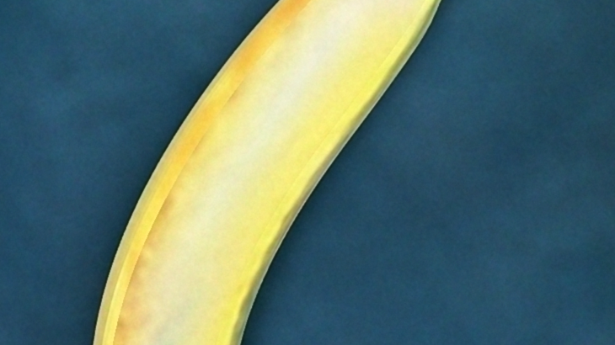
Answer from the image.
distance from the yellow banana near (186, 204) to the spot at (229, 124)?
0.8 inches
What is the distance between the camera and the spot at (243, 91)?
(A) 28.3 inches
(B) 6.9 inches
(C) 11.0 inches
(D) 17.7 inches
(C) 11.0 inches
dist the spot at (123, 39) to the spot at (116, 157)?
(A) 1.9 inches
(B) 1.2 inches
(B) 1.2 inches
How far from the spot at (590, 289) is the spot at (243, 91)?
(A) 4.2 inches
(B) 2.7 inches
(A) 4.2 inches
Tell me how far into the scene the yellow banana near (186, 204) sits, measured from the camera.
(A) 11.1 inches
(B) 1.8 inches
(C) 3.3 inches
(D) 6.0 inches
(A) 11.1 inches
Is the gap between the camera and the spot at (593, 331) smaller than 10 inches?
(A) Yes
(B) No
(B) No
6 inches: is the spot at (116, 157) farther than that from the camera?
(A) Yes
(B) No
(A) Yes
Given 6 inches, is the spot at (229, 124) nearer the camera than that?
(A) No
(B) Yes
(A) No
